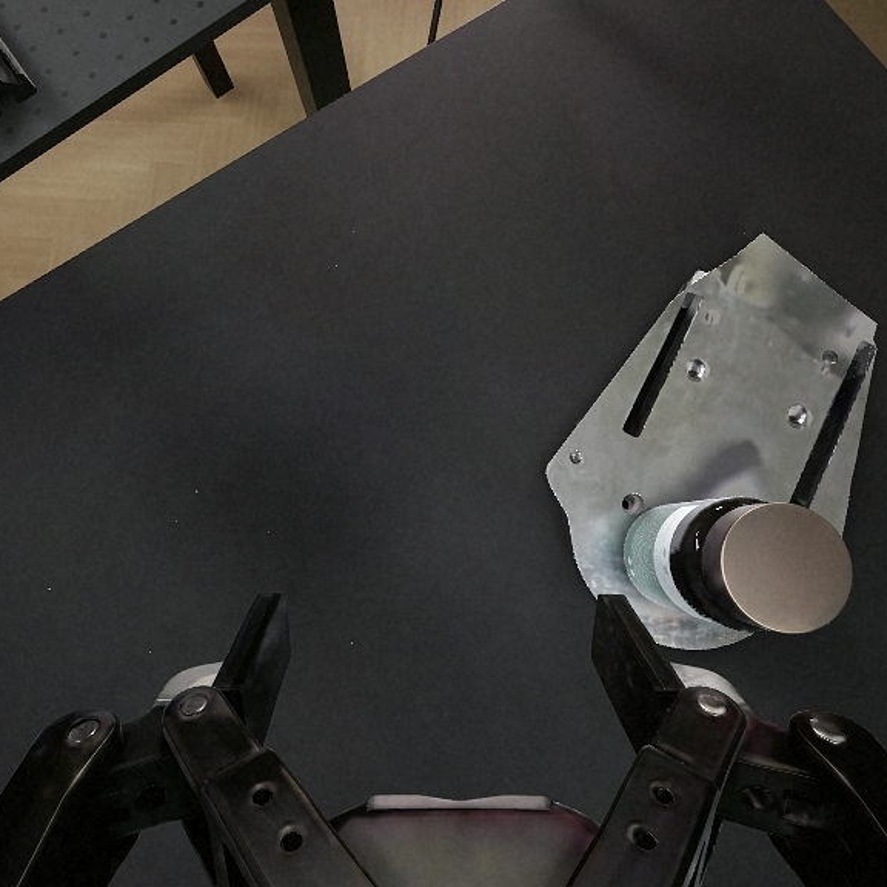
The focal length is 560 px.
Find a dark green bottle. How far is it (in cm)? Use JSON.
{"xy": [789, 542], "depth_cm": 23.6}
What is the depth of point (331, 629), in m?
0.375
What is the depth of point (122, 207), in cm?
126.8
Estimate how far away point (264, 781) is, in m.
0.087
